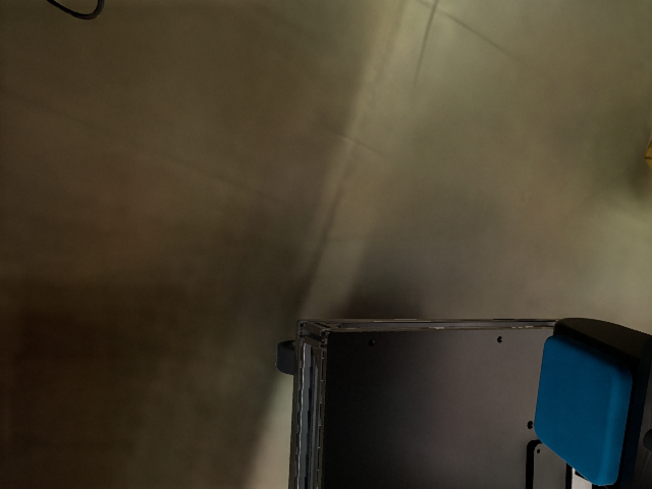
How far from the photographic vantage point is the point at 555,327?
0.096 m

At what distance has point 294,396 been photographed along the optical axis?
0.737m

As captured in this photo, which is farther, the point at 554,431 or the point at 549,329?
the point at 549,329

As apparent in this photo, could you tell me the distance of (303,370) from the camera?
0.712m

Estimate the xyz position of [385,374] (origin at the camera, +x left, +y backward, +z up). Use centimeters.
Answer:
(-8.1, -65.7, -17.6)

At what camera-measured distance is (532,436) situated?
75.7 centimetres

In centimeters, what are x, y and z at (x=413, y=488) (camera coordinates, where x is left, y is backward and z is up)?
(-12.1, -67.0, -33.8)

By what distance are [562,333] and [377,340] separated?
57.1 cm

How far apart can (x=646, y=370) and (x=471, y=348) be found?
2.209 ft

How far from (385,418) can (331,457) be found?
0.089 m

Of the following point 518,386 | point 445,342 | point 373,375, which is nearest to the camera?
point 373,375

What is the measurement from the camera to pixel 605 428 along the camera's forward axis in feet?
0.257

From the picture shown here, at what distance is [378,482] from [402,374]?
0.478ft

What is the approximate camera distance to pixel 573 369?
8.6 cm

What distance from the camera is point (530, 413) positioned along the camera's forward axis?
756 mm

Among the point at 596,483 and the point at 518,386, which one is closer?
the point at 596,483

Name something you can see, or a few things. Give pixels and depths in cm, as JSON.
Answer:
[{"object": "black cord", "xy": [98, 8], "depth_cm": 34.2}]

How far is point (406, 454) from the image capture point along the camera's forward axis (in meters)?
0.668
